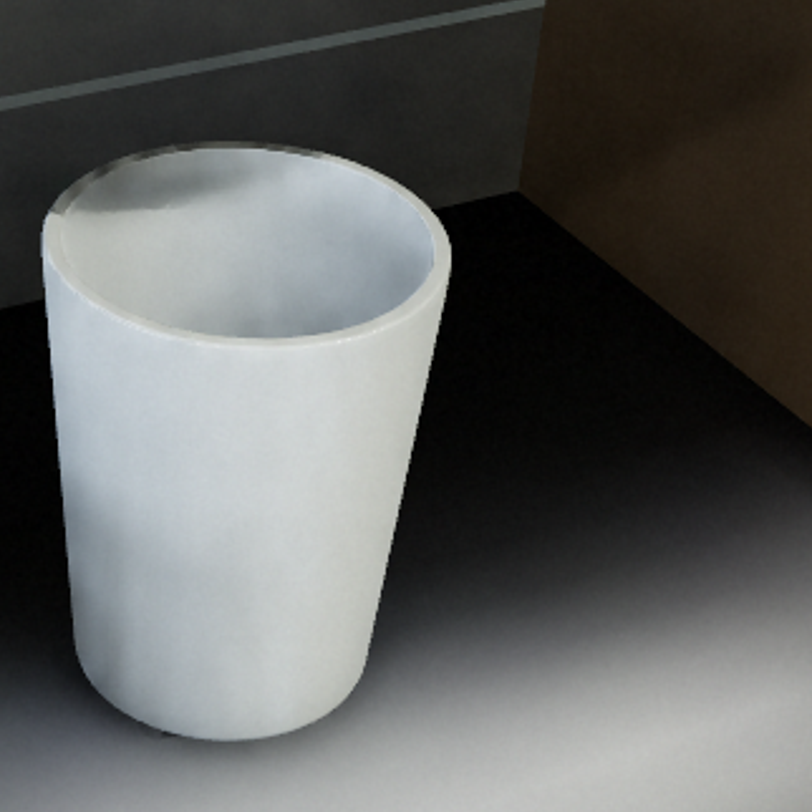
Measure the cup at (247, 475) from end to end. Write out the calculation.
True span ≈ 13.0 cm
Opposite edges: (247, 141), (247, 738)
Apparent span = 738 − 141 = 597 px
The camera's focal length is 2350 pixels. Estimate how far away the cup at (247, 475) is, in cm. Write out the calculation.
Depth = focal length × true span ÷ apparent span = 2350 × 13.0 ÷ 597 = 51.2 cm
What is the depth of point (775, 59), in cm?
61.2
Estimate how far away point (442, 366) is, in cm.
64.8
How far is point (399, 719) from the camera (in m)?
0.528
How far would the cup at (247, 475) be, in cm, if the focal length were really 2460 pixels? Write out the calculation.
Depth = focal length × true span ÷ apparent span = 2460 × 13.0 ÷ 597 = 53.6 cm
